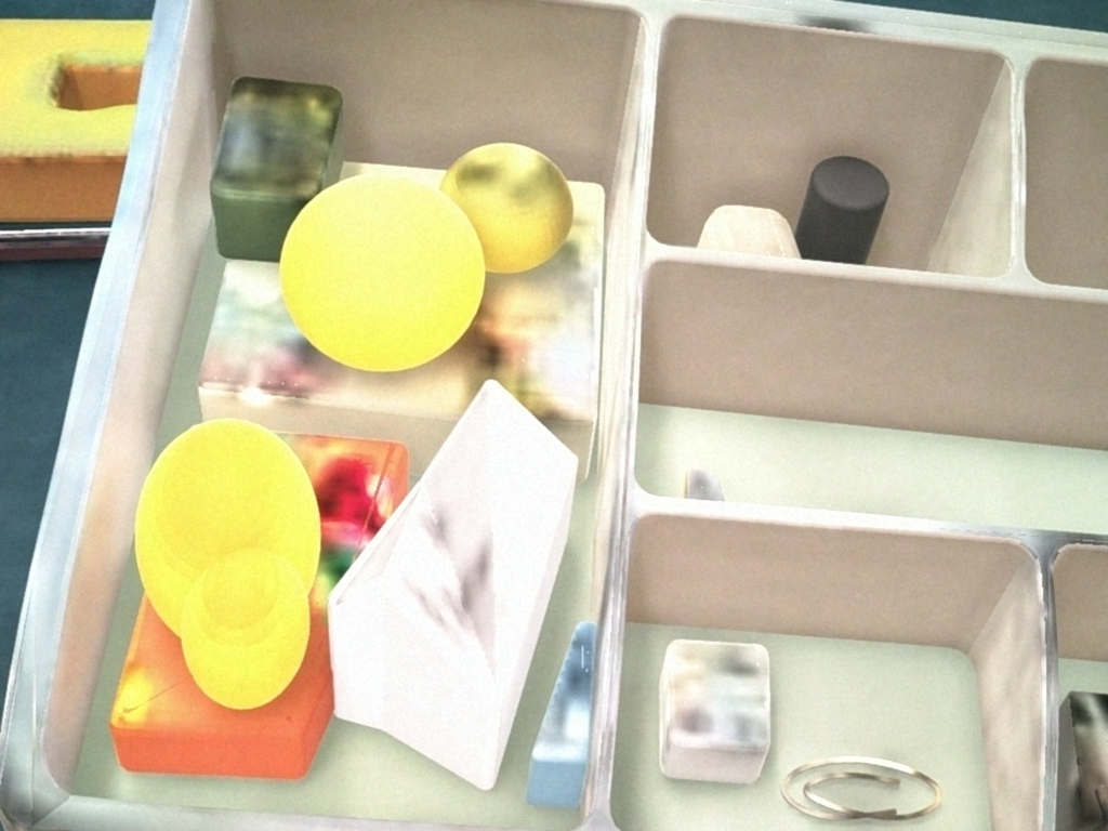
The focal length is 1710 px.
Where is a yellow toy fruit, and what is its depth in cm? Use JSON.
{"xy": [376, 312], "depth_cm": 26.9}
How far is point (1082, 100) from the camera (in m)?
0.310
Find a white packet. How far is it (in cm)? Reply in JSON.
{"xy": [462, 578], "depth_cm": 25.8}
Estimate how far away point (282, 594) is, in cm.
23.6
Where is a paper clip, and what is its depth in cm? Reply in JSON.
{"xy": [891, 817], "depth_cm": 26.5}
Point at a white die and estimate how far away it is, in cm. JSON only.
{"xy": [699, 699], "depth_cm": 26.3}
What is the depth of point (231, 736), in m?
0.251
